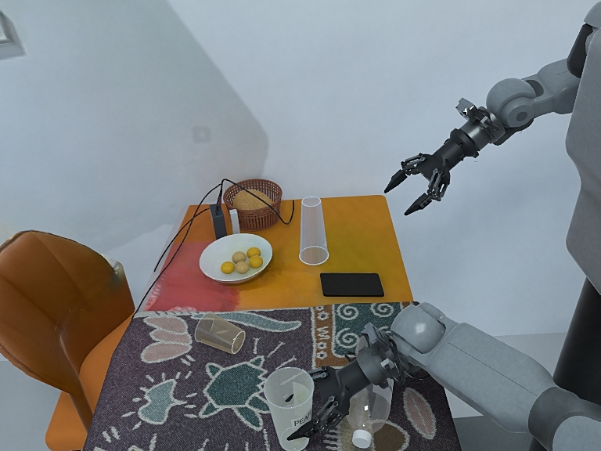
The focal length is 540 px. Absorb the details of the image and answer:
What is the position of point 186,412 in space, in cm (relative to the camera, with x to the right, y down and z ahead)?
(-22.4, 36.7, 106.5)

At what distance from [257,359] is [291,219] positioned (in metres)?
0.534

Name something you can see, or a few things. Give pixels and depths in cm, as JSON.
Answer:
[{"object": "translucent brownish cup", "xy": [211, 332], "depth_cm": 116.1}, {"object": "black phone", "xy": [336, 283], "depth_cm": 134.9}, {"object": "frosted plastic cup", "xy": [312, 205], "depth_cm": 133.9}, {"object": "black charger block", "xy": [217, 221], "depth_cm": 149.1}, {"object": "translucent container", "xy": [302, 388], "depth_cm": 96.4}]

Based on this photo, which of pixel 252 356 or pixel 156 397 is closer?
pixel 156 397

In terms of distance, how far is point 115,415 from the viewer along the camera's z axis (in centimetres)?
106.6

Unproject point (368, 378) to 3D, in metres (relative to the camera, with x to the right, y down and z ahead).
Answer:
(0.113, 0.252, 0.892)

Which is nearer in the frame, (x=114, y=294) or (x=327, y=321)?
(x=327, y=321)

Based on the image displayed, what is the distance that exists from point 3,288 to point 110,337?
0.376 meters

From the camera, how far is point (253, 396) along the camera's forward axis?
108.7cm

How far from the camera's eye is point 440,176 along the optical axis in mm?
1085

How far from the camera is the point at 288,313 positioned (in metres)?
1.256

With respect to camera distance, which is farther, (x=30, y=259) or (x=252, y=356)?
(x=30, y=259)

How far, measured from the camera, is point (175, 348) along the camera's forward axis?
1.198 metres

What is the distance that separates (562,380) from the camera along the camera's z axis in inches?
38.83

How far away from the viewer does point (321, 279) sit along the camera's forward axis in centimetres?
136.4

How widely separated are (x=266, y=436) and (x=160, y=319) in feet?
1.331

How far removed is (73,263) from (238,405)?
67.0cm

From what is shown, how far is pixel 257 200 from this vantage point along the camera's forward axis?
1.579 m
